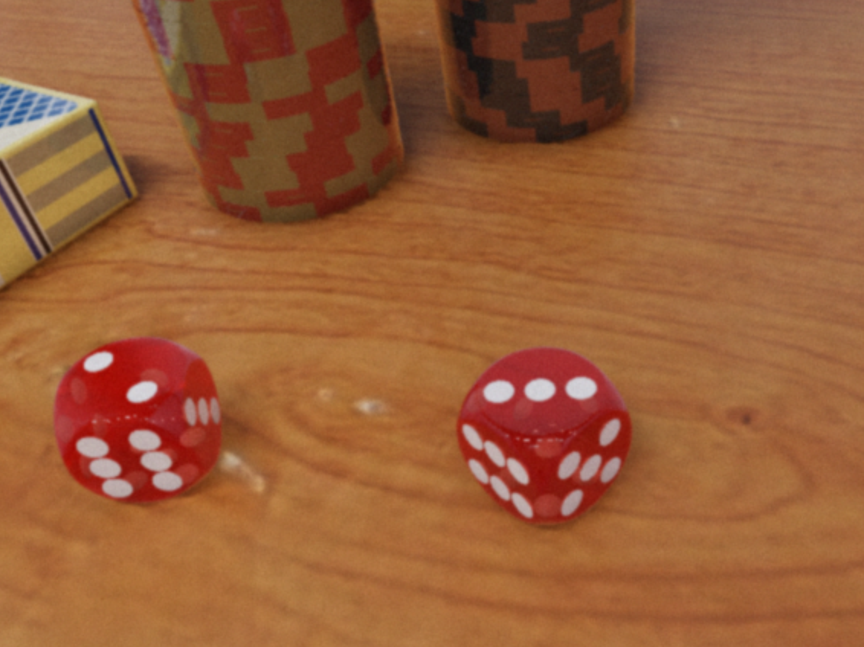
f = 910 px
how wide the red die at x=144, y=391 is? 21 mm.
